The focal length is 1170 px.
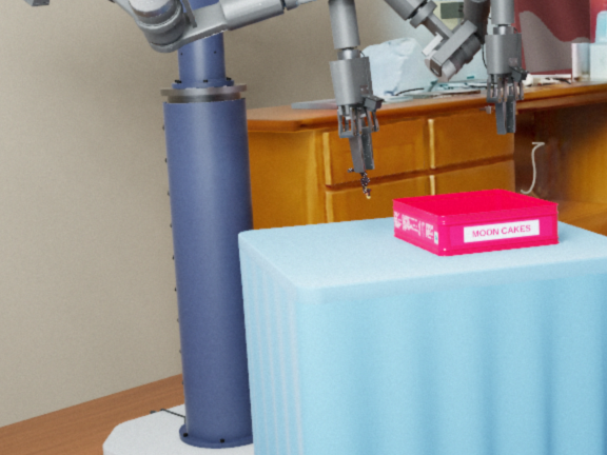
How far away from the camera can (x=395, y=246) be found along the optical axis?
6.929 ft

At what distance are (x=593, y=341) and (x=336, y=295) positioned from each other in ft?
1.488

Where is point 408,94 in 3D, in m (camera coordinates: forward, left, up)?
(3.479, -0.311, 0.396)

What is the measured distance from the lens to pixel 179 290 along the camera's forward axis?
2.554m

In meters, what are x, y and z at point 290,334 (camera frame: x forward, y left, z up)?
(1.930, 0.022, -0.176)

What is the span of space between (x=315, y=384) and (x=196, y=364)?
74.6 cm

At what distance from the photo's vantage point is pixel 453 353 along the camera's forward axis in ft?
6.185

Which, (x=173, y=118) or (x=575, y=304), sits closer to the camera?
(x=575, y=304)

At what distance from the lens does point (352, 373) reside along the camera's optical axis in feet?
6.065

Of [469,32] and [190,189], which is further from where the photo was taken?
[469,32]

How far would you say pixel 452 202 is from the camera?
2.253 m

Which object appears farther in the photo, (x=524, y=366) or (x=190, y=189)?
(x=190, y=189)

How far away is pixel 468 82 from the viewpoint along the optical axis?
3.649 metres

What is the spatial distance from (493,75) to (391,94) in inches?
44.16

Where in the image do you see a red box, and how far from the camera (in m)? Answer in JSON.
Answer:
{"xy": [526, 224], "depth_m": 2.029}

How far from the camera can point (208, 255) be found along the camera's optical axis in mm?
2497

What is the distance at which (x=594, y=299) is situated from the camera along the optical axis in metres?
1.926

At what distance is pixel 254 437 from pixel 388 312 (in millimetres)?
675
